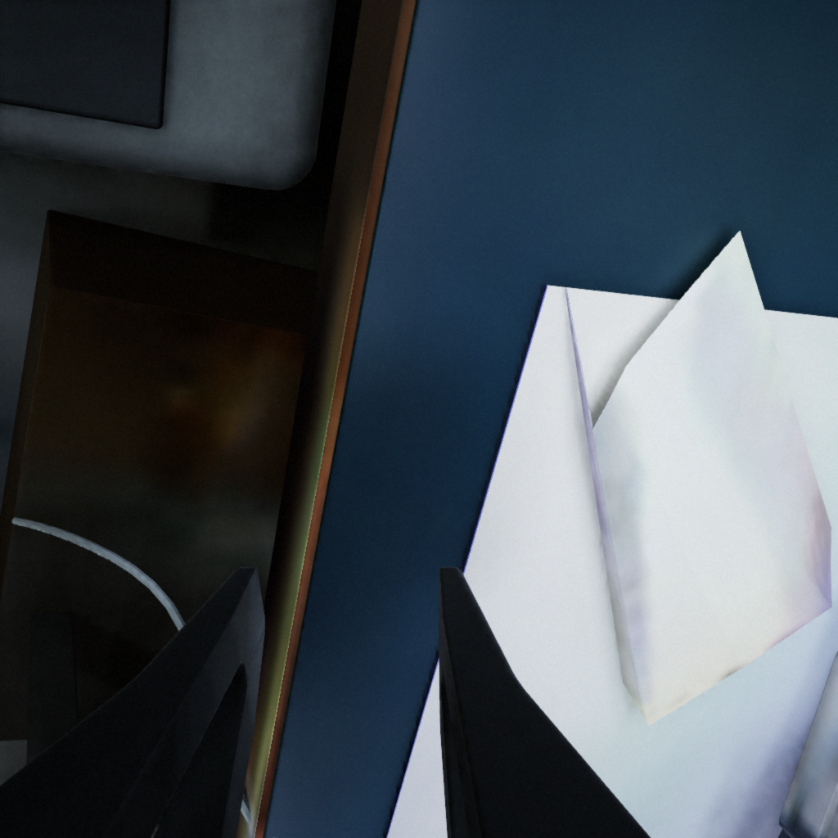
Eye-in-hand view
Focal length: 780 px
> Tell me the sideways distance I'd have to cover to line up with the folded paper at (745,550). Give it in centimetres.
11.6 cm to the right
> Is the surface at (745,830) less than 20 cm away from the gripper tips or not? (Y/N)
N
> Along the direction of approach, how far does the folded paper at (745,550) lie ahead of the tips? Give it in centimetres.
About 9.1 cm
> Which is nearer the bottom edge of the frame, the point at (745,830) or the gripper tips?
The point at (745,830)
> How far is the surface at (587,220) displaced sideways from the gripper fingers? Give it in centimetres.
5.4 cm to the right
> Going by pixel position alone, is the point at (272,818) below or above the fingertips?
Below
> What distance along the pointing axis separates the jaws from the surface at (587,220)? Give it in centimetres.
About 10.1 cm
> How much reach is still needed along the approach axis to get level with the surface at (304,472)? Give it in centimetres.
About 7.0 cm
